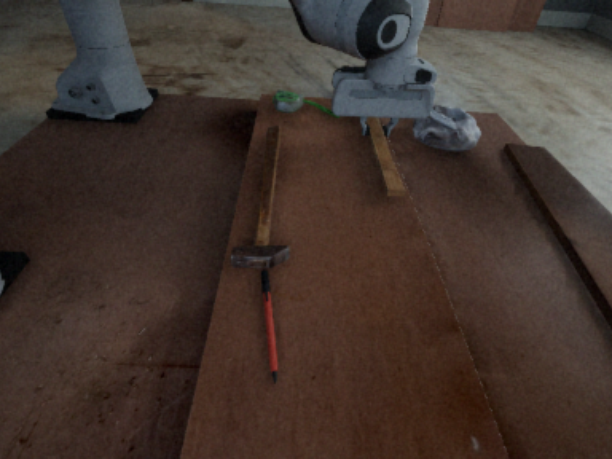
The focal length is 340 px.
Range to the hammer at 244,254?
17.6 inches
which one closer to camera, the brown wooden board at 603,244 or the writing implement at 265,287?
the writing implement
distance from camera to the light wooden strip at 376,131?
28.1 inches
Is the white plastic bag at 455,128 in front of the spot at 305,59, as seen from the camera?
yep
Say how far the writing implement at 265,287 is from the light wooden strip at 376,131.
17.8 inches
